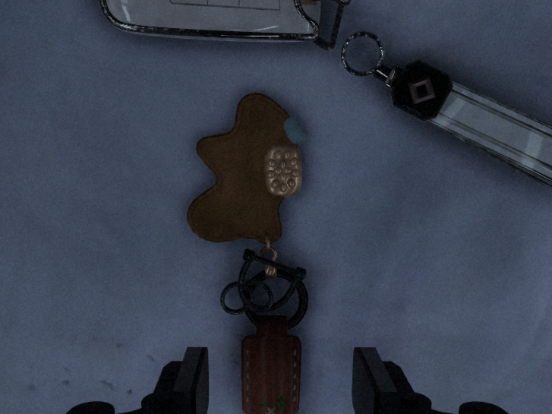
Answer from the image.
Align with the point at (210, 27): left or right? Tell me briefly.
The point at (210, 27)? left.
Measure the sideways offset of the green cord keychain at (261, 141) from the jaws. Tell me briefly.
Best guess: 7 mm left.
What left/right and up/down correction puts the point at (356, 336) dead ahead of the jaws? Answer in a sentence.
Adjust 30 mm right and 3 mm up.
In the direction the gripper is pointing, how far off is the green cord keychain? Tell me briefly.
Something like 26 mm.
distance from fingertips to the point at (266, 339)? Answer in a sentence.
It measures 21 mm.
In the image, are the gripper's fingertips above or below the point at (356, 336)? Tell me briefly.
The gripper's fingertips appear below the point at (356, 336) in the image.
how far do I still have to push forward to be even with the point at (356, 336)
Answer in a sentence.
The point at (356, 336) is 30 mm ahead.
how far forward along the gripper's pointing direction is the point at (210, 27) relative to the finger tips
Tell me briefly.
Something like 14 mm.
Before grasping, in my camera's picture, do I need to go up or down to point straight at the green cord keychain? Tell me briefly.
Needs to go up.
